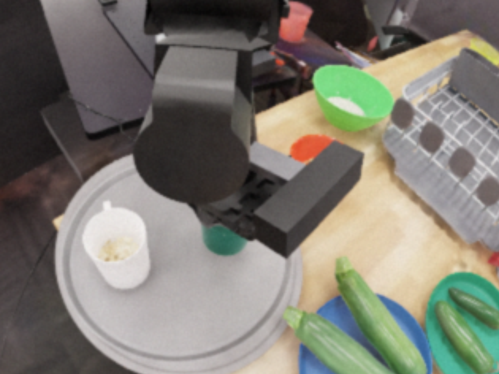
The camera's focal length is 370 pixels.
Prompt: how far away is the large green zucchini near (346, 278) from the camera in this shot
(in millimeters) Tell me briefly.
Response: The large green zucchini near (346, 278) sits about 418 mm away.

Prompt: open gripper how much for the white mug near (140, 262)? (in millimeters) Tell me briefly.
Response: I'd put it at 72 mm.

